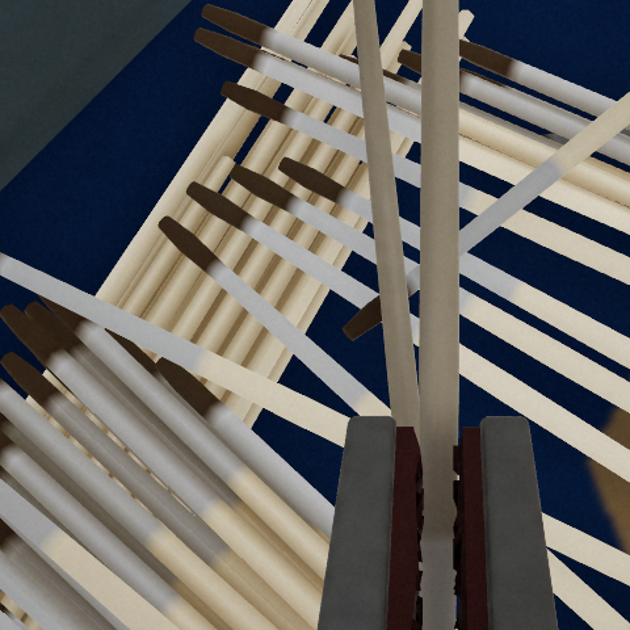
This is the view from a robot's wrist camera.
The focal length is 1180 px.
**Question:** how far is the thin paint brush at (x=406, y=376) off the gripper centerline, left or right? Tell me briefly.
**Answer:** Probably 0.5 cm to the left.

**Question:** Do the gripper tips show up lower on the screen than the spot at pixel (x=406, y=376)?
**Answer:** Yes.

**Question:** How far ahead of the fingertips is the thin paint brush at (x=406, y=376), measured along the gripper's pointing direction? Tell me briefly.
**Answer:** Still 5.1 cm.

